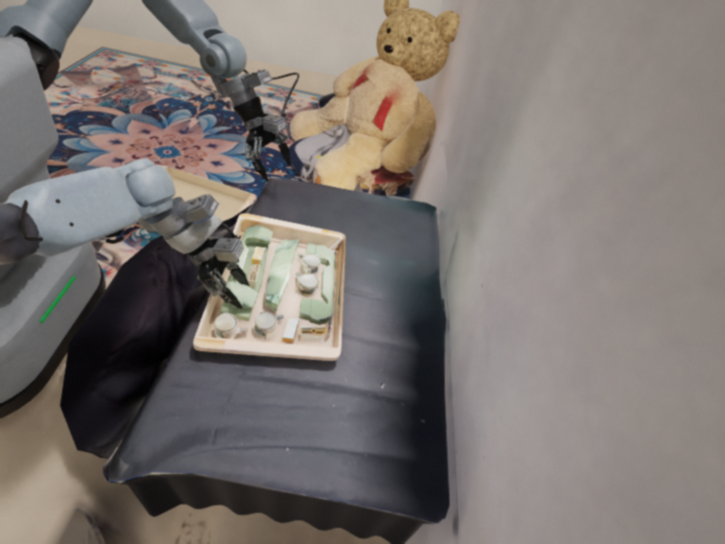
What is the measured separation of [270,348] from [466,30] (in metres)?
1.449

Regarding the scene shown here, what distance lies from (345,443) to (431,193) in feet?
3.535

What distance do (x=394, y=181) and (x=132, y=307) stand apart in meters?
1.266

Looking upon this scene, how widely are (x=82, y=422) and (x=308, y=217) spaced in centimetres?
74.5

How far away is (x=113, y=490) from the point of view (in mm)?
1048

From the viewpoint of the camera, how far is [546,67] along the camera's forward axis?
79.6 centimetres

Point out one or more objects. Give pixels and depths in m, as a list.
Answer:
- plush teddy bear (379,92): 1.979 m
- long green strip (272,295): 0.990 m
- white caster wheel (222,331): 0.907 m

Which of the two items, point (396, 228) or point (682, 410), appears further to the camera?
point (396, 228)

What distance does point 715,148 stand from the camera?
374mm

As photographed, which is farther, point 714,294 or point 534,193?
point 534,193

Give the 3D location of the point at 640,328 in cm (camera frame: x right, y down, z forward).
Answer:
(26.3, 5.3, 42.1)

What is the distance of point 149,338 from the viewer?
1.155 metres

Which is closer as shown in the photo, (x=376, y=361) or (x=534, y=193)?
(x=534, y=193)

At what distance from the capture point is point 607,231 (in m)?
0.506

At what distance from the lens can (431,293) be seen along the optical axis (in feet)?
3.762

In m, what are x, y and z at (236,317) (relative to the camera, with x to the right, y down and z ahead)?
(-0.274, 0.100, 0.970)

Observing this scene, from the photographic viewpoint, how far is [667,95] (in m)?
0.448

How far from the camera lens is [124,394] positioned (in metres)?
1.068
